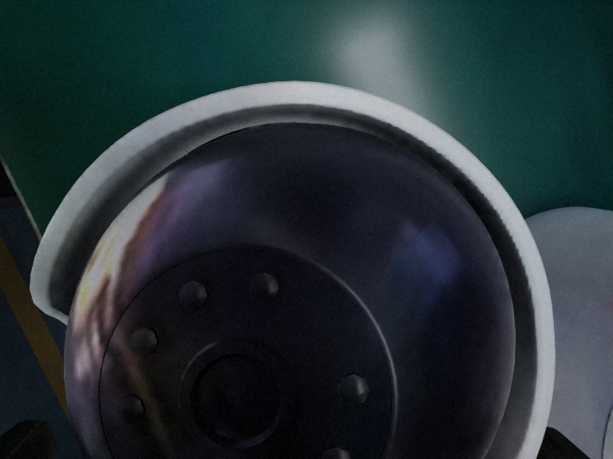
The distance from the camera to point (558, 46) is 0.19 m.
Along the camera's viewing axis, point (451, 143) is 0.07 m out.
In this image, the depth of point (229, 204) is roughly 0.06 m.
Point (471, 331) is at a depth of 0.06 m.
Straight-line distance, point (558, 46) to point (532, 307): 0.15 m.
